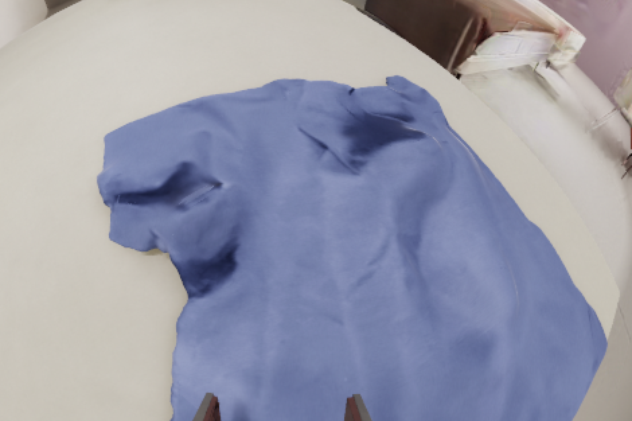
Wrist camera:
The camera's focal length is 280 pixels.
[request] Where does pixel column 241, row 199 sit laterally compared with the fingertips? Report lengths in metres.
[reply] Left by 0.029 m.
[request] Quick one: gripper-relative move to pixel column 266, row 295, all three components? Report lengths in metres.
[reply] Left by 0.011 m, up by 0.041 m, forward by 0.063 m.
[request] Distance from the jaw tips to pixel column 241, row 199 along the approach axis? Report lengths in metres.
[reply] 0.083 m.
